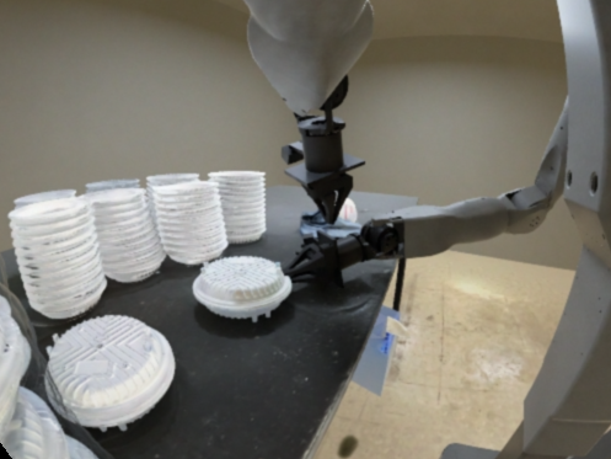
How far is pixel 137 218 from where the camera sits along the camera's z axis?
0.50 meters

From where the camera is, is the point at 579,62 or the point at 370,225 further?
the point at 370,225

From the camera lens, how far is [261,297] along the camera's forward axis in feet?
1.33

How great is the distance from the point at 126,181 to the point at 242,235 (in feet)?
1.36

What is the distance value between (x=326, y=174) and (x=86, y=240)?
0.40 m

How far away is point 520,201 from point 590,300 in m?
0.37

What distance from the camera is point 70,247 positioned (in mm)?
333

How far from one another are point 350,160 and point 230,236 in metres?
0.46

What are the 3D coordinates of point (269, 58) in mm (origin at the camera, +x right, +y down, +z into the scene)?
(-36, -152, 220)

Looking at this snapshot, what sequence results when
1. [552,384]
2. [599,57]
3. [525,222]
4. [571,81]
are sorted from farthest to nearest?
[525,222]
[552,384]
[571,81]
[599,57]

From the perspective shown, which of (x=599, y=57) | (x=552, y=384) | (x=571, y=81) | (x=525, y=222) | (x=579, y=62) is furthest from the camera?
(x=525, y=222)

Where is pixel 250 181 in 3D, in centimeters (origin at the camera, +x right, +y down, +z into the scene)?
(-14.9, -12.6, 73.6)

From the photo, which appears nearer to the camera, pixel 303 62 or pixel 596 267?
pixel 303 62

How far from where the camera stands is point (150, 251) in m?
0.53

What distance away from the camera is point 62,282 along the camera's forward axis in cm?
31.7

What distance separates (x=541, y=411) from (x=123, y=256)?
0.83m

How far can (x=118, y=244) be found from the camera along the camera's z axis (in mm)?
475

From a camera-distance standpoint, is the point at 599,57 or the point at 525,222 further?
the point at 525,222

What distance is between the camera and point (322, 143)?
35.7 centimetres

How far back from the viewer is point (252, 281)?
16.63 inches

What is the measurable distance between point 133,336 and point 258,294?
191 mm

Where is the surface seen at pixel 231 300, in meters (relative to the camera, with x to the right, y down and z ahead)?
(-0.108, 0.103, 0.394)

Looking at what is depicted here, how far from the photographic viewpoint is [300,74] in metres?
0.22
